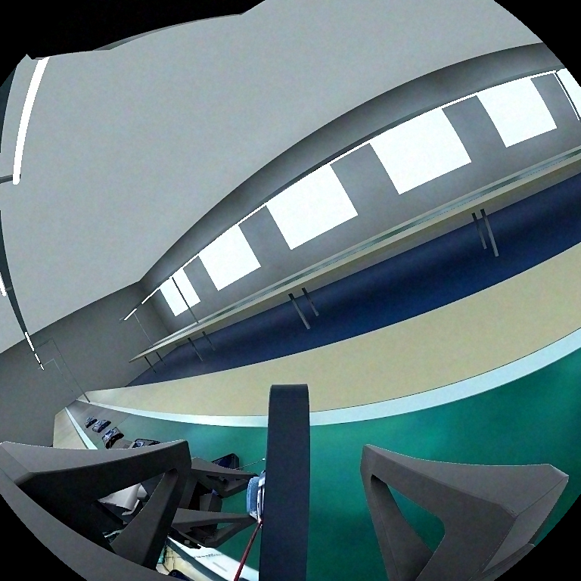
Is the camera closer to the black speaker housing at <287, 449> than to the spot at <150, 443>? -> yep
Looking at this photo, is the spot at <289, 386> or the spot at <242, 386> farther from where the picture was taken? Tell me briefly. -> That would be the spot at <242, 386>.
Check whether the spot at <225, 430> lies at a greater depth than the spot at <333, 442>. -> yep
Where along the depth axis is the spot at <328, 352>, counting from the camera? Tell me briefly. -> 91.8 cm, roughly.
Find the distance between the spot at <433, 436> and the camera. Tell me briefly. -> The camera is 34.5 cm from the spot at <433, 436>.
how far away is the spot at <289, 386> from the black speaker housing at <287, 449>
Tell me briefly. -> Somewhere around 3.1 cm.
